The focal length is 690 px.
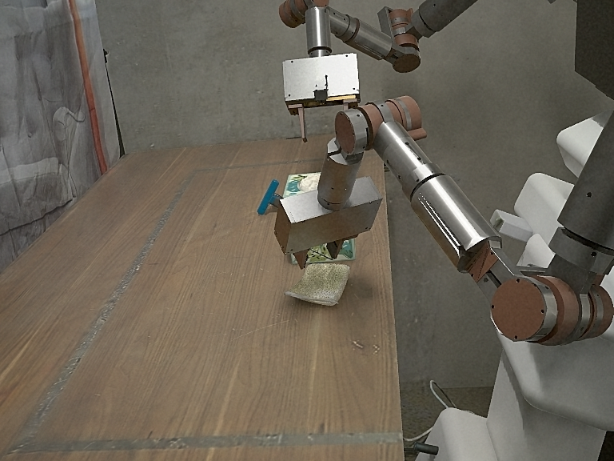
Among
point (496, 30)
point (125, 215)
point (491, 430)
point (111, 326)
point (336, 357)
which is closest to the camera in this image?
point (336, 357)

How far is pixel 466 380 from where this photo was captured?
7.286 ft

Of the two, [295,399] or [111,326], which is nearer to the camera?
[295,399]

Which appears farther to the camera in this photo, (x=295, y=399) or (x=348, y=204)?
(x=348, y=204)

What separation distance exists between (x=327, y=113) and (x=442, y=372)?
914mm

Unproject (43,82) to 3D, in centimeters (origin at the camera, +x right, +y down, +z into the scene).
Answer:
(-58.8, -32.9, 154.4)

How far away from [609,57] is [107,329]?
2.856 feet

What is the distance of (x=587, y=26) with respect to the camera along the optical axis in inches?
44.44

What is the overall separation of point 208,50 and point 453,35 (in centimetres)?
66.1

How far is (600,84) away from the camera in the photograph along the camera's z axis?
1.088 m

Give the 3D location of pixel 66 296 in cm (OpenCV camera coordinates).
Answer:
(-41.8, 11.5, 120.4)

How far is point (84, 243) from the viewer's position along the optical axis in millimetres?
1417

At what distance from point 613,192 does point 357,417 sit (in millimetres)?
382

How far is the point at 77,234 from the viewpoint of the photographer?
1.466m

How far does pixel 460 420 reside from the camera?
57.24 inches

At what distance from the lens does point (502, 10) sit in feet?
5.851

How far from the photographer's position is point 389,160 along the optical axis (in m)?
0.829
